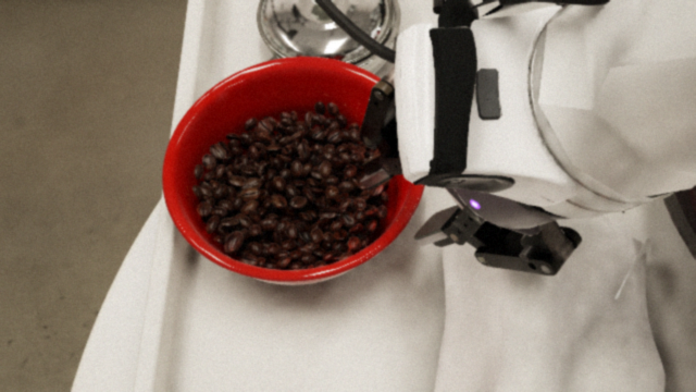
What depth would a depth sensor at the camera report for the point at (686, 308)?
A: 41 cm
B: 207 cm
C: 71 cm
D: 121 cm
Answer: C: 71 cm
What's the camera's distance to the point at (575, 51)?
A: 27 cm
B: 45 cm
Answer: B: 45 cm
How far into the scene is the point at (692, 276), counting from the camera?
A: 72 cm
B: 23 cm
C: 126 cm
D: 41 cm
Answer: A: 72 cm
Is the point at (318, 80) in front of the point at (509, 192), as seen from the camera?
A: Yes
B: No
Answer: B: No
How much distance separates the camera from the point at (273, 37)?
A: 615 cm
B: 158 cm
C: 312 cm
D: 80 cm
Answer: D: 80 cm
